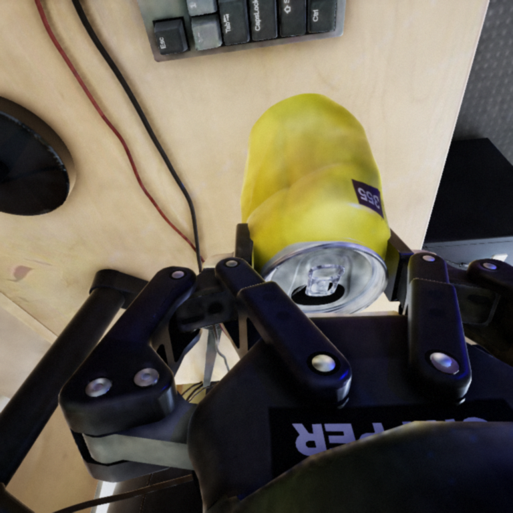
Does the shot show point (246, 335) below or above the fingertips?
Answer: below
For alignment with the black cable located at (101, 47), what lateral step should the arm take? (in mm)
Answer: left: 137 millimeters
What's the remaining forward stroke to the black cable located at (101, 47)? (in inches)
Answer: 5.6 inches
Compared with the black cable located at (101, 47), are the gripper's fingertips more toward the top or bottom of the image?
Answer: bottom
